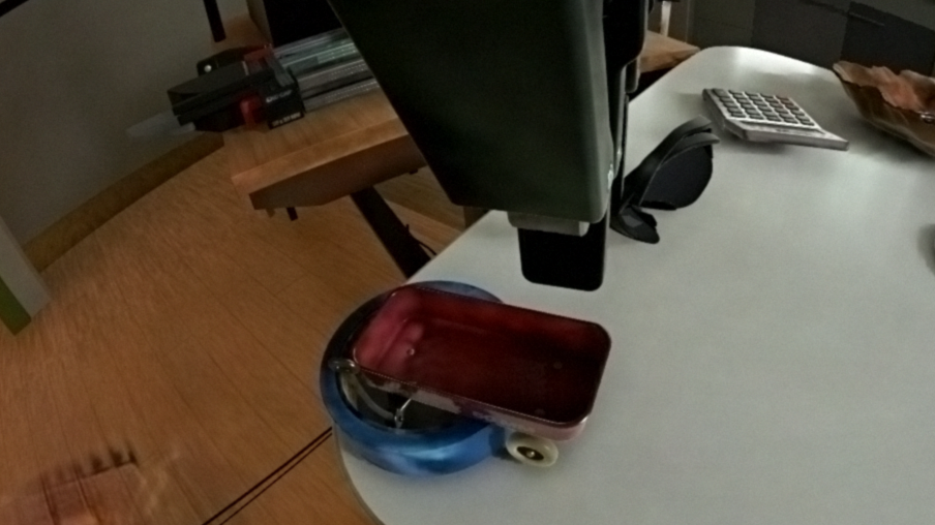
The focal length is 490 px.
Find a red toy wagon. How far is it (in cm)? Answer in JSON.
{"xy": [482, 378], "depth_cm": 19.7}
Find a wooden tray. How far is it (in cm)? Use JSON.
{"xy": [882, 104], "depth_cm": 35.1}
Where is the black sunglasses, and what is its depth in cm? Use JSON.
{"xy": [661, 177], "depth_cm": 32.9}
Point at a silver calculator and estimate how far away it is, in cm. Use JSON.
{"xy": [765, 127], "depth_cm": 35.2}
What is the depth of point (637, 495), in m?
0.181
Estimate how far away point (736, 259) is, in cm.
27.6
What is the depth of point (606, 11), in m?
0.105
